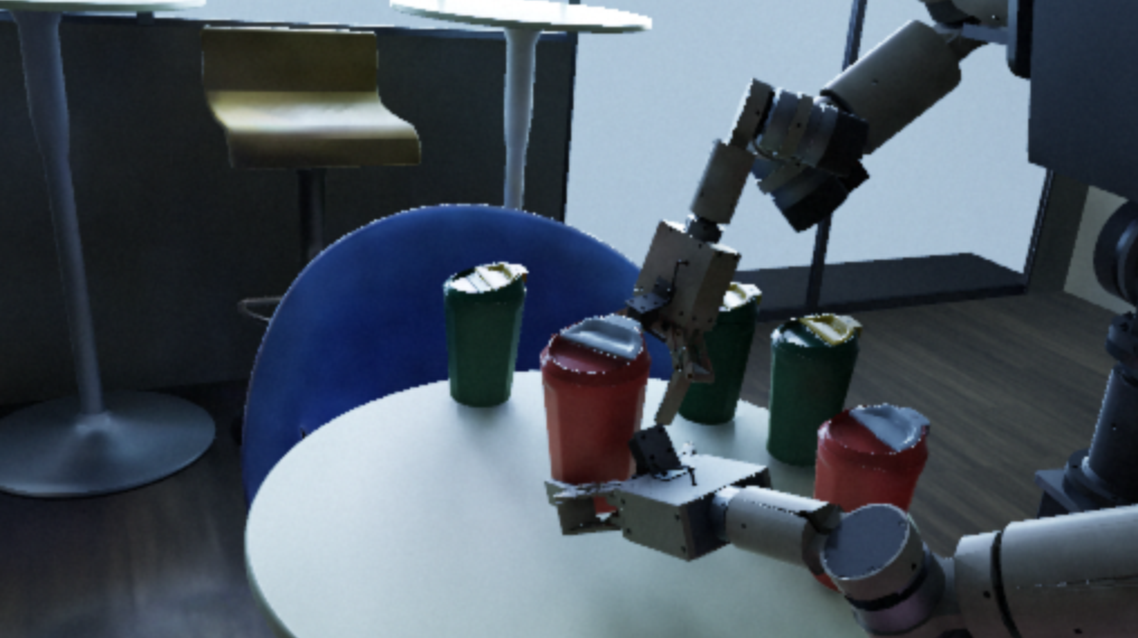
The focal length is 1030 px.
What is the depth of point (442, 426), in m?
1.065
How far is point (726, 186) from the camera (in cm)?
96.7
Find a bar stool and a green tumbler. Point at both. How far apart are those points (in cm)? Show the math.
Bar stool: pixel (312, 104), depth ≈ 232.2 cm
Green tumbler: pixel (491, 359), depth ≈ 108.7 cm
Difference in the image plane ≈ 76.0 cm
Depth difference = 232.2 - 108.7 = 123.5 cm
Total distance = √(difference in the image plane² + depth difference²) = √(76.0² + 123.5²) = 145.0 cm
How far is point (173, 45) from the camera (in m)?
2.337
